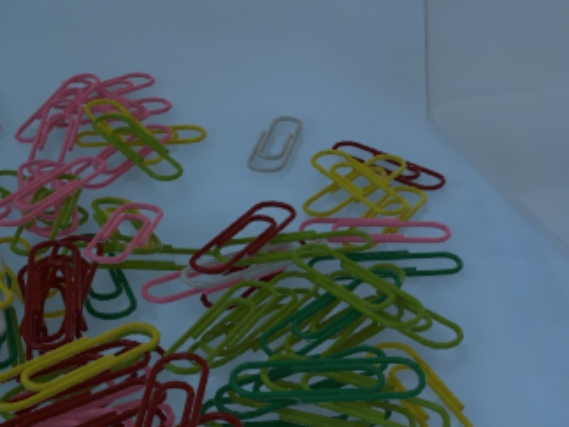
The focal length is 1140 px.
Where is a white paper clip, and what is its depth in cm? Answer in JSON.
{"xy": [257, 151], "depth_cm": 24.3}
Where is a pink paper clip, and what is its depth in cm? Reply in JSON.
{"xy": [62, 90], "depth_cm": 25.8}
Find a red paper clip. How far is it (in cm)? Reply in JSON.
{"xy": [172, 357], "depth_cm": 16.2}
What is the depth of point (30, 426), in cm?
15.1
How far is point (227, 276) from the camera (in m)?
0.191
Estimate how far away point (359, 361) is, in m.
0.166
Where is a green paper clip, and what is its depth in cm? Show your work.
Pixel: (313, 368)
Opposite edges: (230, 384), (426, 377)
Span in pixels = sqrt((426 - 230)^2 + (384 - 377)^2) = 196 px
Real span: about 2.8 cm
Depth = focal length * real span / span in pixels = 1140 * 2.8 / 196 = 16.3 cm
